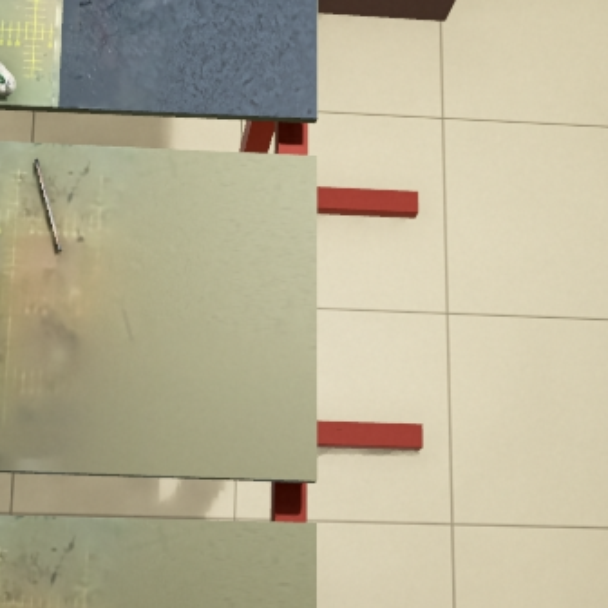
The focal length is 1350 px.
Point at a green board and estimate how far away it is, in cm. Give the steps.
Location: (201, 297)
Opposite edges: (93, 475), (103, 146)
Size in the image = √((103 − 93)² + (475 − 146)²) = 329 px
Real size ≈ 40.1 cm
Depth = focal length × real size ÷ size in the image = 1350 × 40.1 ÷ 329 = 164.5 cm
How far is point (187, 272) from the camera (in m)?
1.617
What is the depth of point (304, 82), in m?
1.693
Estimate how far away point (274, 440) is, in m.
1.576
